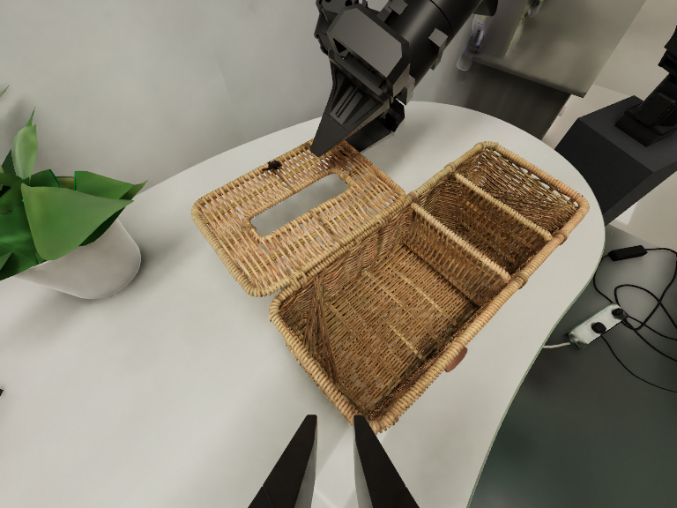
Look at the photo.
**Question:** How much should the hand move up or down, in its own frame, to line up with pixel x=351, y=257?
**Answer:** up 0.4 inches

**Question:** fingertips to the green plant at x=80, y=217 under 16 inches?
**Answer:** yes

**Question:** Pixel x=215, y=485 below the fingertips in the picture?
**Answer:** yes

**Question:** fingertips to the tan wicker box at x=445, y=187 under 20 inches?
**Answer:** yes

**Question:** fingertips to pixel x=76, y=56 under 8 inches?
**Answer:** no

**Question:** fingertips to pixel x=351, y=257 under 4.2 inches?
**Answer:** no

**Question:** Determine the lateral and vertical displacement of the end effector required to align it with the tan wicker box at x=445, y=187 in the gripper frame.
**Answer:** right 4.7 inches; up 2.9 inches

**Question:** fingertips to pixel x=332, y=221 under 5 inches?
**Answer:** no

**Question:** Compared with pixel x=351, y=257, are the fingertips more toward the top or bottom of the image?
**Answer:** bottom

